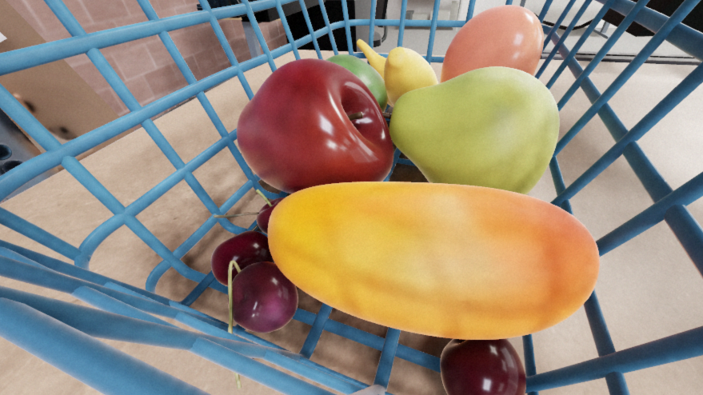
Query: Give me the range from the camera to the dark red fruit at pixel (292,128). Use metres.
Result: 0.111 m.
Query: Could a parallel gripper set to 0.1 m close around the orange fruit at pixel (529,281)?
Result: Yep.
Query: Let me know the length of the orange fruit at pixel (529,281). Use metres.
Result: 0.093 m.
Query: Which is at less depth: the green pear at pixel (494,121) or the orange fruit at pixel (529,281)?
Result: The orange fruit.
